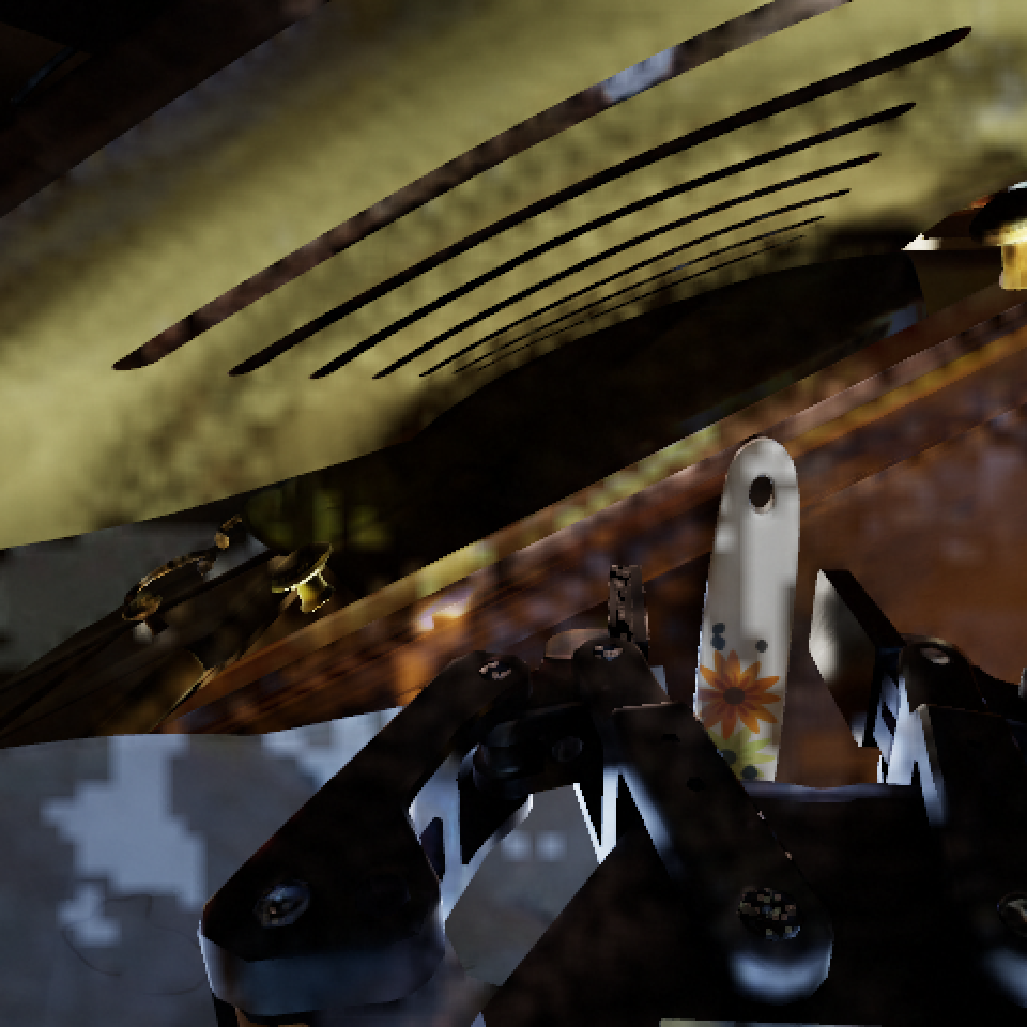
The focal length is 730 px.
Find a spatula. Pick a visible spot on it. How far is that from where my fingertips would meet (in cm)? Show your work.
Where the fingertips would meet: at (725, 605), depth: about 17.1 cm
Spatula: at (726, 681), depth: about 17.7 cm
Forward = object depth - fingertip depth = 17.7 - 17.1 = 0.6 cm
Right of the fingertips: about 0.1 cm
Down from the fingertips: about 1.9 cm
Distance = sqrt(forward^2 + right^2 + down^2) = sqrt(0.6^2 + 0.1^2 + 1.9^2) = 2.0 cm
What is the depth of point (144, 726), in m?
0.34
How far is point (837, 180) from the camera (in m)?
0.27
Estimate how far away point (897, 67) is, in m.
0.18
